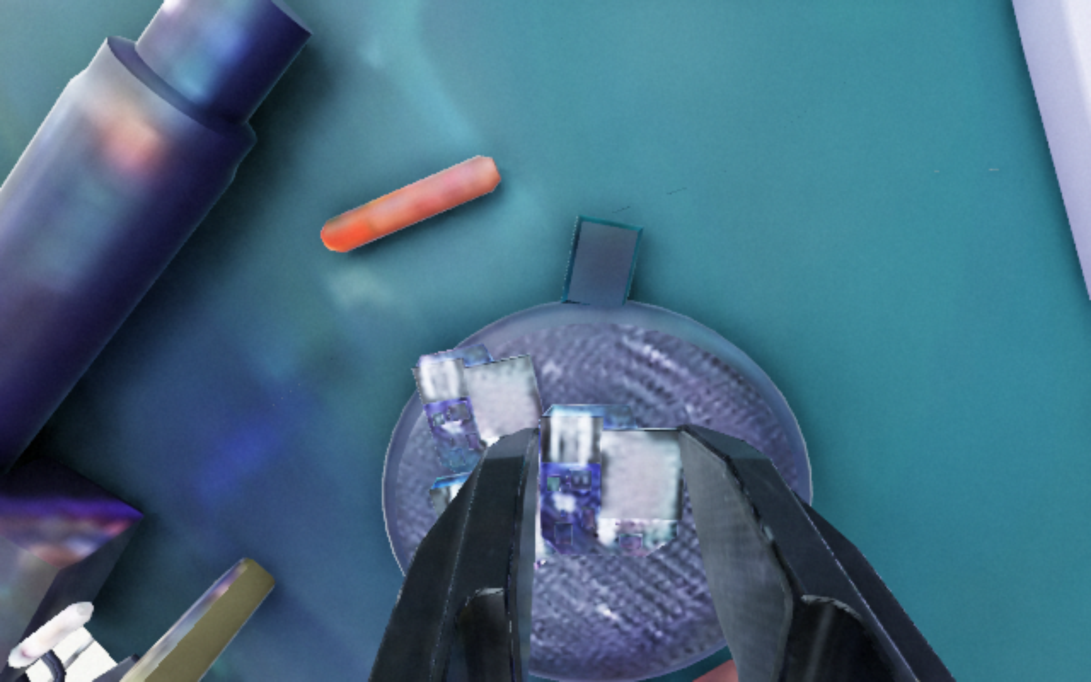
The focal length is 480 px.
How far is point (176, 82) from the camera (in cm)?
9.6
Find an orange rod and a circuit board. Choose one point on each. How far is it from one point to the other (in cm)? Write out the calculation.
Orange rod: at (367, 225), depth ≈ 11.8 cm
Circuit board: at (621, 468), depth ≈ 10.3 cm
Difference in the image plane ≈ 8.2 cm
Depth difference = 11.8 - 10.3 = 1.5 cm
Straight-line distance = √(difference in the image plane² + depth difference²) = √(8.2² + 1.5²) = 8.3 cm
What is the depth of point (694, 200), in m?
0.123
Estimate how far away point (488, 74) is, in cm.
11.7
